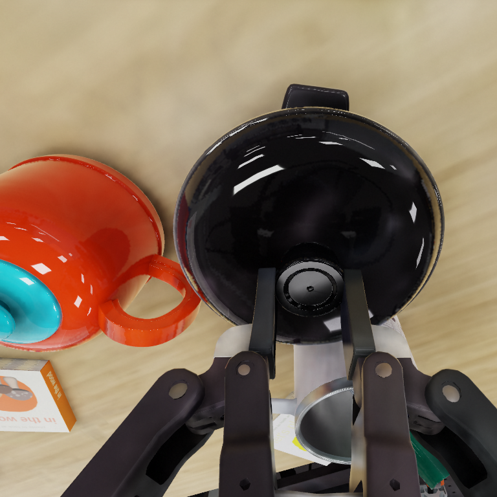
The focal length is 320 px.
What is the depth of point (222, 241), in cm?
13.8
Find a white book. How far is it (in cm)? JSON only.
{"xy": [19, 397], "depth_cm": 31.5}
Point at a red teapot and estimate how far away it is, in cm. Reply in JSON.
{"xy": [95, 262], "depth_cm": 16.7}
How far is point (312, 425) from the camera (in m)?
0.233
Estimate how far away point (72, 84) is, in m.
0.188
